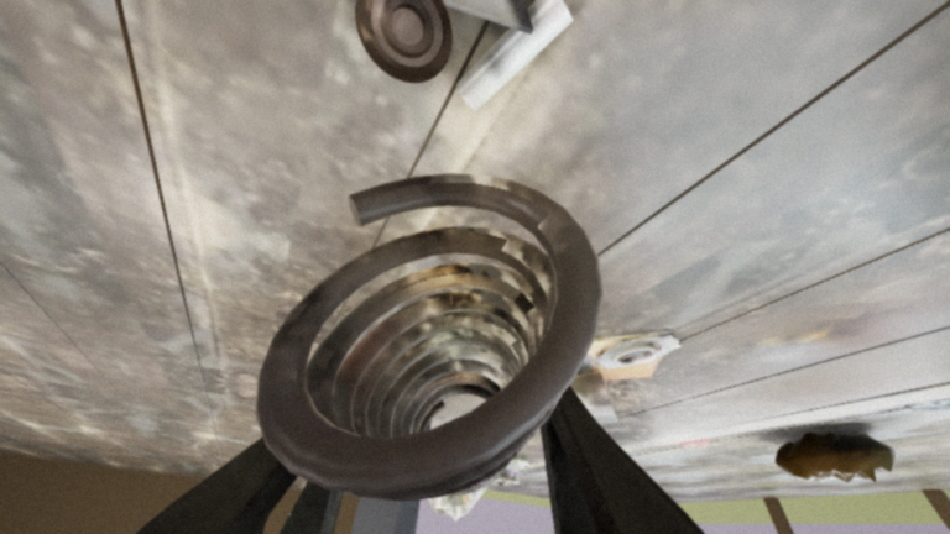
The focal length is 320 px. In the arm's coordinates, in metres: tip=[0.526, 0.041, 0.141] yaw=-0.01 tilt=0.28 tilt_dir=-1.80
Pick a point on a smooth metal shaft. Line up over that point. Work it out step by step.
Smooth metal shaft: at (523, 47)
Spot straight below the gripper: (476, 149)
Offset right in the picture ≈ 0.024 m
Offset up in the picture ≈ 0.068 m
Picture right, in the arm's axes = (cos(yaw), sin(yaw)) = (cos(-0.01), sin(-0.01)) = (1.000, -0.010)
Picture up, in the arm's axes = (-sin(yaw), cos(yaw)) = (0.010, 1.000)
Move = offset right × picture right + offset up × picture up = 0.024 × (1.000, -0.010) + 0.068 × (0.010, 1.000) = (0.025, 0.068) m
Target = tip + move = (0.526, 0.041) + (0.025, 0.068) = (0.551, 0.109) m
Distance to move = √(0.025² + 0.068²) = 0.072 m
Lined up to begin with (within 0.02 m)? 0.072 ≥ 0.02, so no
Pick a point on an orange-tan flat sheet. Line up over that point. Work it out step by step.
Orange-tan flat sheet: at (590, 364)
Spot straight below the gripper: (476, 149)
Offset right in the picture ≈ 0.169 m
Offset up in the picture ≈ -0.329 m
Picture right, in the arm's axes = (cos(yaw), sin(yaw)) = (cos(-0.01), sin(-0.01)) = (1.000, -0.010)
Picture up, in the arm's axes = (-sin(yaw), cos(yaw)) = (0.010, 1.000)
Move = offset right × picture right + offset up × picture up = 0.169 × (1.000, -0.010) + (-0.329) × (0.010, 1.000) = (0.166, -0.331) m
Target = tip + move = (0.526, 0.041) + (0.166, -0.331) = (0.692, -0.290) m
Distance to move = √(0.166² + (-0.331)²) = 0.370 m
Lined up to begin with (within 0.02 m)? 0.370 ≥ 0.02, so no
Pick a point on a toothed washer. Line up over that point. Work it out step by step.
Toothed washer: at (617, 352)
Spot straight below the gripper: (476, 149)
Offset right in the picture ≈ 0.186 m
Offset up in the picture ≈ -0.269 m
Picture right, in the arm's axes = (cos(yaw), sin(yaw)) = (cos(-0.01), sin(-0.01)) = (1.000, -0.010)
Picture up, in the arm's axes = (-sin(yaw), cos(yaw)) = (0.010, 1.000)
Move = offset right × picture right + offset up × picture up = 0.186 × (1.000, -0.010) + (-0.269) × (0.010, 1.000) = (0.183, -0.271) m
Target = tip + move = (0.526, 0.041) + (0.183, -0.271) = (0.709, -0.230) m
Distance to move = √(0.183² + (-0.271)²) = 0.327 m
Lined up to begin with (within 0.02 m)? 0.327 ≥ 0.02, so no
